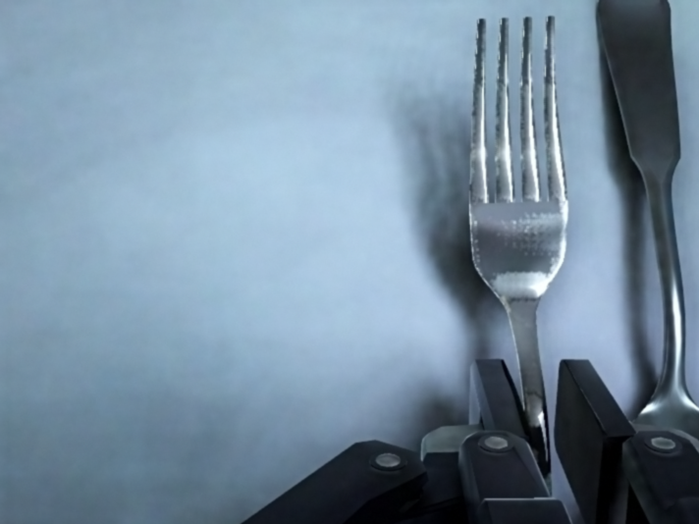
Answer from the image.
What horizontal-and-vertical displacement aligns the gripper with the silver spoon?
The offset is 3.9cm right and 6.7cm up.
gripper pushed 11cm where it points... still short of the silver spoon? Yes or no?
no
